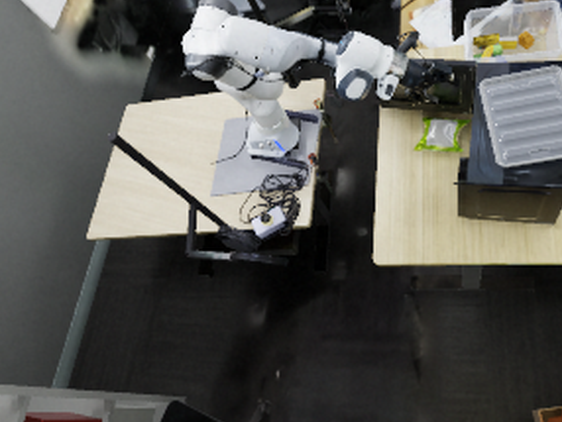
Where along the depth axis is the microwave at (494,189), counting from the camera (m)? Approximately 1.16 m.
Work out which of the clear plastic storage box lid at (551,126) and the spot at pixel (360,371) is closer to the camera. Looks like the clear plastic storage box lid at (551,126).
Tell me the distance from the viewpoint to the green noodle packet at (443,130). Use m. Depth: 1.49 m.
